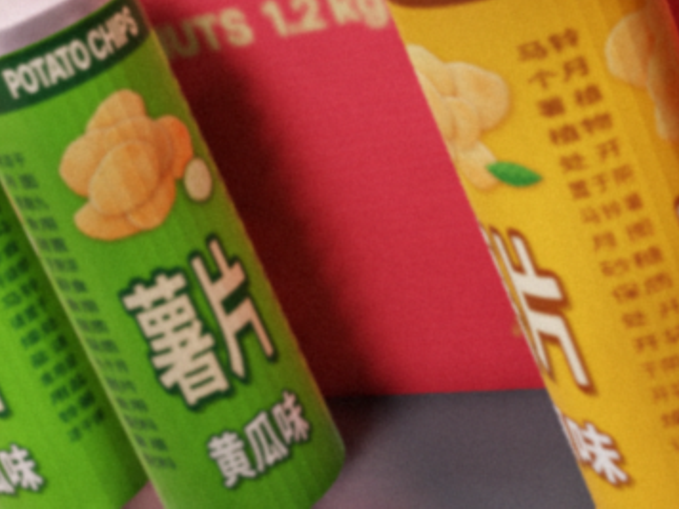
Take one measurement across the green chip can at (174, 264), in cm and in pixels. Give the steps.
Actual size: about 6.8 cm
Opposite edges: (68, 314), (245, 231)
Size in the image = sqrt((245 - 68)^2 + (314 - 231)^2) = 195 px
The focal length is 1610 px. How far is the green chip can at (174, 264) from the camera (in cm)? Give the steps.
Distance from the camera = focal length * actual size / size in the image = 1610 * 6.8 / 195 = 56.1 cm
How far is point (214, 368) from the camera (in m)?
0.550
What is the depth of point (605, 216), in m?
0.435
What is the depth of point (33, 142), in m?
0.527
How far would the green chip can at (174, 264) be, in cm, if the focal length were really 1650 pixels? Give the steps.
Distance from the camera = focal length * actual size / size in the image = 1650 * 6.8 / 195 = 57.5 cm
